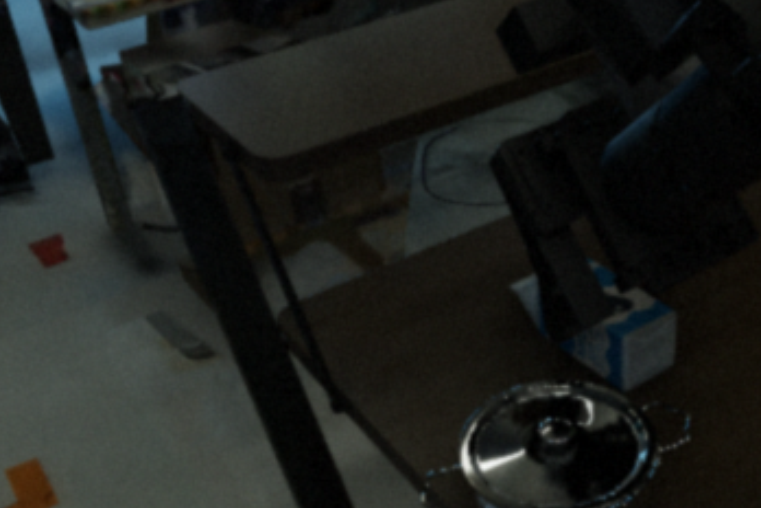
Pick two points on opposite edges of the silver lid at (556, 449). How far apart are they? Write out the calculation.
True size ≈ 9.9 cm
Endpoints: (457, 449), (658, 449)
Size in the image = 658 - 457 = 201 px
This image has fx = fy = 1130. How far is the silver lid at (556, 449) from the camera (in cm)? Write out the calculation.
Depth = focal length * true size / size in the image = 1130 * 9.9 / 201 = 55.7 cm
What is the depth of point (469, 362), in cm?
67.0
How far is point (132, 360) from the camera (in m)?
1.848
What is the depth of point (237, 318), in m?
0.695
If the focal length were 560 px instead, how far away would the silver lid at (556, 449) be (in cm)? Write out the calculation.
Depth = focal length * true size / size in the image = 560 * 9.9 / 201 = 27.6 cm
